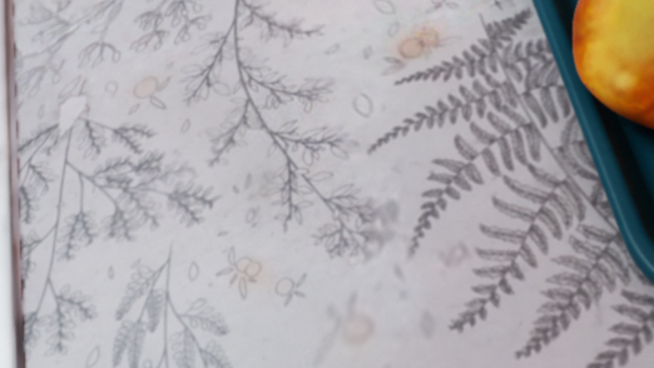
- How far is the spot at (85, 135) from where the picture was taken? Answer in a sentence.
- In this image, the depth of the spot at (85, 135) is roughly 402 mm.
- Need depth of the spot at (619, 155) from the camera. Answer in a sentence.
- The distance between the camera and the spot at (619, 155) comes out to 310 mm.
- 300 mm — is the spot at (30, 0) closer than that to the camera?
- no
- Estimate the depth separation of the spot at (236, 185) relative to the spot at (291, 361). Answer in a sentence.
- Along the viewing axis, the spot at (236, 185) lies beyond the spot at (291, 361) by 48 mm.
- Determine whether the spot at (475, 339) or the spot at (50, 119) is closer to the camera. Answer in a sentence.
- Comparing the spot at (475, 339) and the spot at (50, 119), the smaller distance from the camera belongs to the spot at (475, 339).
